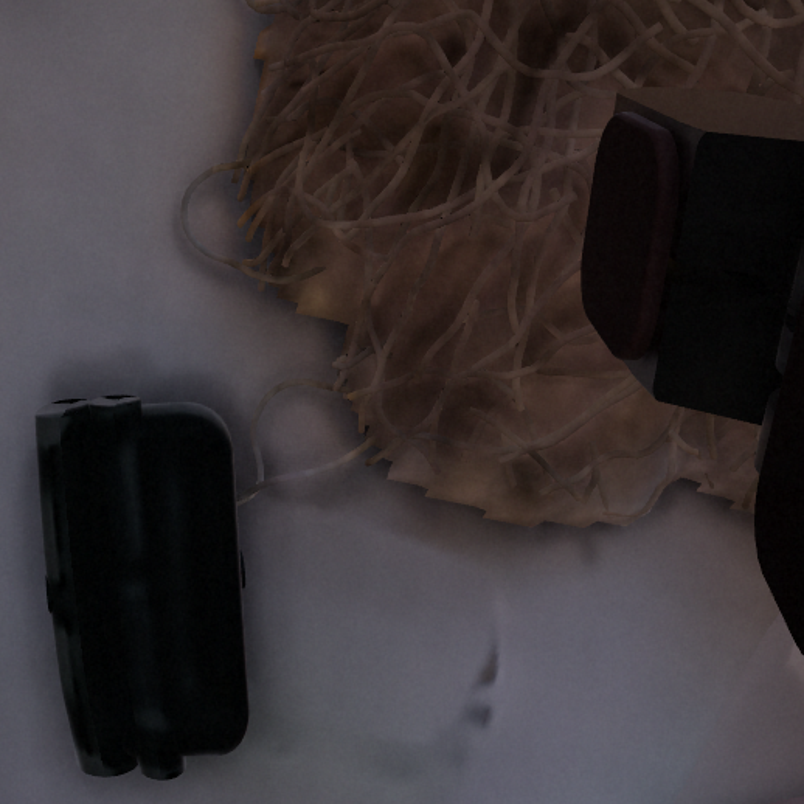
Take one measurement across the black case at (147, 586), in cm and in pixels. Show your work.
Real span ≈ 5.4 cm
Endpoints: (46, 595), (244, 579)
Span in the image = sqrt((244 - 46)^2 + (595 - 579)^2) = 199 px
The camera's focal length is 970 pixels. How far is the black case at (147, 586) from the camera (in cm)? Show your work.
Depth = focal length * real span / span in the image = 970 * 5.4 / 199 = 26.3 cm
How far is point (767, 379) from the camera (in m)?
0.112
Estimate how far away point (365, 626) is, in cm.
29.3
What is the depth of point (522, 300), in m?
0.236
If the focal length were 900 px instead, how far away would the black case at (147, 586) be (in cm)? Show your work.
Depth = focal length * real span / span in the image = 900 * 5.4 / 199 = 24.4 cm
